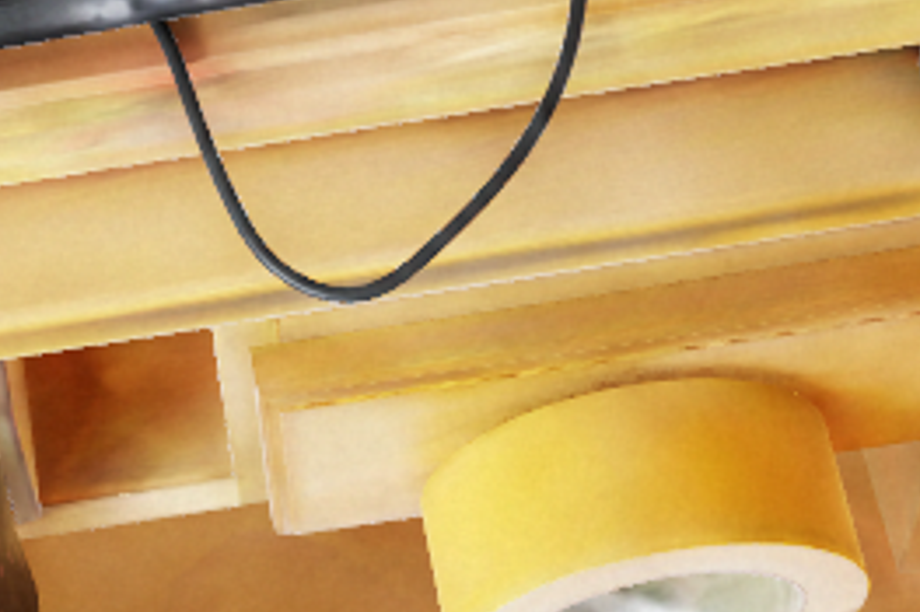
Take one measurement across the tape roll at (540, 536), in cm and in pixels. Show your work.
Actual size ≈ 11.3 cm
Opposite edges: (438, 581), (846, 500)
Apparent size = sqrt((846 - 438)^2 + (581 - 500)^2) = 416 px
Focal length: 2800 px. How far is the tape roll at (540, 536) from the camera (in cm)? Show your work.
Depth = focal length * actual size / apparent size = 2800 * 11.3 / 416 = 76.1 cm
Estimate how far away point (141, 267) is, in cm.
62.5
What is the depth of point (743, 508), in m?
0.740
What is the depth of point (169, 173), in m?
0.628
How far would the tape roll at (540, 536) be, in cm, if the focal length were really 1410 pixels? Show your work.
Depth = focal length * actual size / apparent size = 1410 * 11.3 / 416 = 38.3 cm
